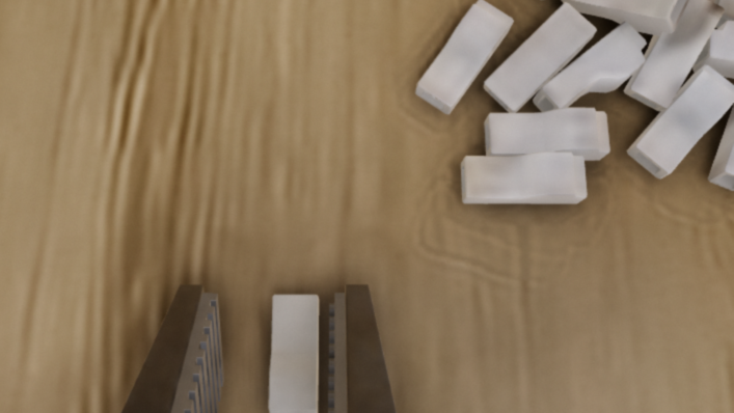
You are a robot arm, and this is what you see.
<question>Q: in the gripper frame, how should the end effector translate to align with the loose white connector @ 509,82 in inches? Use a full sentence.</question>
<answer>Lining the jaws up with the loose white connector @ 509,82 requires a translation of 2.1 inches right and 1.5 inches up.</answer>
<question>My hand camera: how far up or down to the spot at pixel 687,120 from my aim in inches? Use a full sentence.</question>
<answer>Seen from the wrist camera, the spot at pixel 687,120 sits off the gripper axis vertically, at 1.2 inches up.</answer>
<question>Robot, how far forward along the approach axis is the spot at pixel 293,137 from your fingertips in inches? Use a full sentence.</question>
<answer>Only counting the approach direction, the spot at pixel 293,137 is forward of the fingertip plane by 1.7 inches.</answer>
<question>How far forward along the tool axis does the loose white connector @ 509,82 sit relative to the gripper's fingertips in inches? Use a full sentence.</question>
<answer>Depth-wise, along the approach, the loose white connector @ 509,82 lies in front of the fingers by 1.8 inches.</answer>
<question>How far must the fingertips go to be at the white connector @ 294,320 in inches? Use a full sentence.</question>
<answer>Distance from the claw tips to the white connector @ 294,320 is estimated at 0.5 inches.</answer>
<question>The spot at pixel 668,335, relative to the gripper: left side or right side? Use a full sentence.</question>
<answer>In this image, the spot at pixel 668,335 sits on the gripper's right.</answer>
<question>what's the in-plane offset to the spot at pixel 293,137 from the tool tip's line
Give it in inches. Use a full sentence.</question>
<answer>Lining up the fingers on the spot at pixel 293,137 means moving them 0.1 inches right and 1.0 inches up.</answer>
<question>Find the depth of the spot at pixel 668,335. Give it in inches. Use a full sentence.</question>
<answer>The spot at pixel 668,335 is at a depth of 6.8 inches.</answer>
